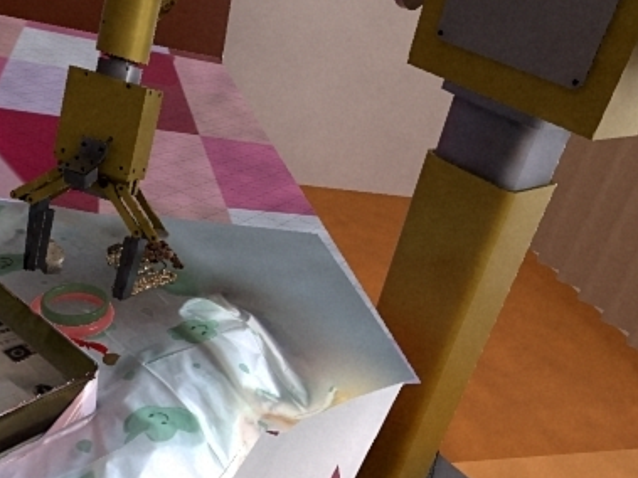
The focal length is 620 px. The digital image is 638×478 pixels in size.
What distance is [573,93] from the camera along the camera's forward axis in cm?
77.8

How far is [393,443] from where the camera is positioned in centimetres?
109.0

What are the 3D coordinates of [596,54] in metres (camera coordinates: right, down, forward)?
(0.335, -0.218, 0.753)

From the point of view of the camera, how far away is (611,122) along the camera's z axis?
788 millimetres

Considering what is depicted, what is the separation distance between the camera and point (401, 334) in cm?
103.7

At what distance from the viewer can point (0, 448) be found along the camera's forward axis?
1.688 ft

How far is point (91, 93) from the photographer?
2.078 feet

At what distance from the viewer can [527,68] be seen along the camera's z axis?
0.811m

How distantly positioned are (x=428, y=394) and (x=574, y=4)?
617 millimetres

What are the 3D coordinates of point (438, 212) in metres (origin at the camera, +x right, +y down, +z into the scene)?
(0.185, -0.037, 0.949)

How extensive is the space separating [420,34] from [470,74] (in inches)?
4.13

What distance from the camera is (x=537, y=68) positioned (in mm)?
802

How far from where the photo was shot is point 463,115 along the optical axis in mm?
905

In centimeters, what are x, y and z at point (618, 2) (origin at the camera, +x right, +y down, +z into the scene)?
(34.8, -27.0, 72.7)

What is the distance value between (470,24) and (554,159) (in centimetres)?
23.6

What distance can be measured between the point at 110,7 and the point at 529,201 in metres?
0.613

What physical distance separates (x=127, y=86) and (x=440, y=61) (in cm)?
46.8
